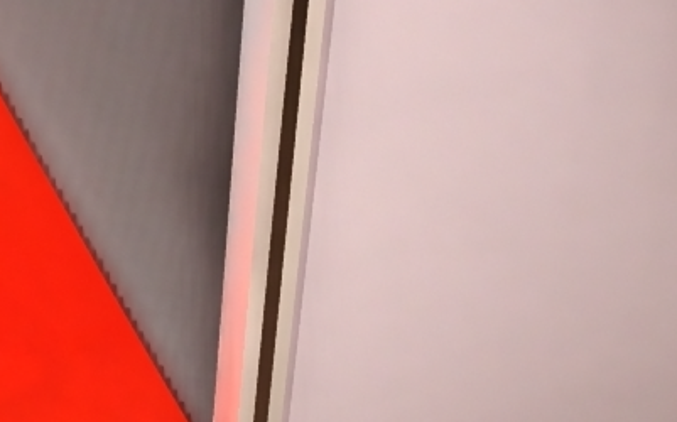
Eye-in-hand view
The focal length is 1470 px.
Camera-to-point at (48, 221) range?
8.6cm.
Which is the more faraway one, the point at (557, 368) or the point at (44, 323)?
The point at (44, 323).
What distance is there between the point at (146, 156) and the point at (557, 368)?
4.6cm.
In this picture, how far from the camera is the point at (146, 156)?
8.3cm.
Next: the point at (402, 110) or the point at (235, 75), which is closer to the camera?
The point at (402, 110).
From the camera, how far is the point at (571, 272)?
3.9cm.
